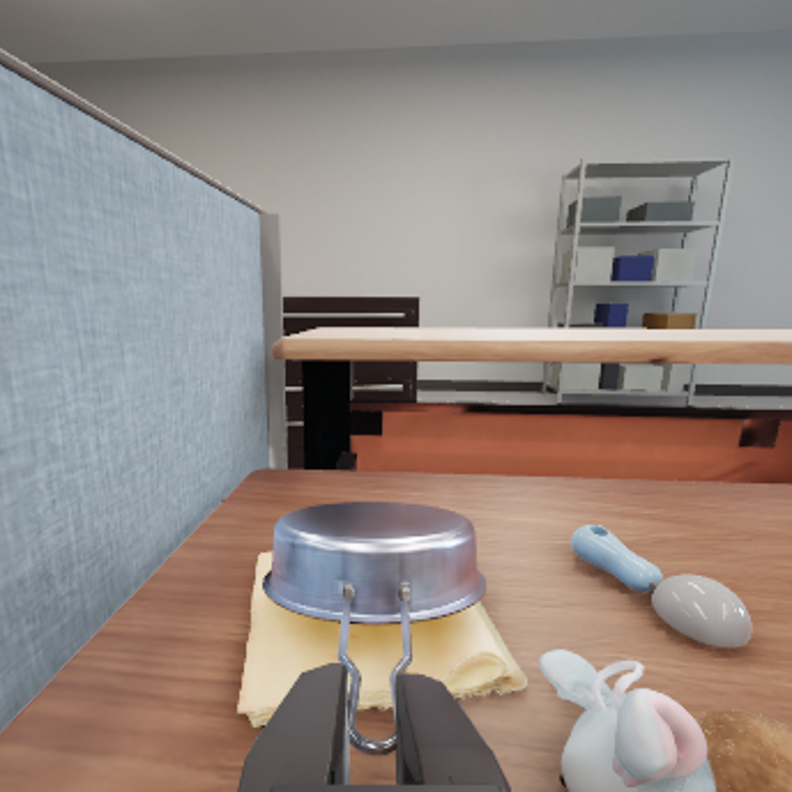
The blue grey utensil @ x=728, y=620: still ahead of the fingertips after they advance 10 centimeters in the direction they face?
=> No.
I need to line up with the blue grey utensil. How far sideways, in centimetres?
=> right: 15
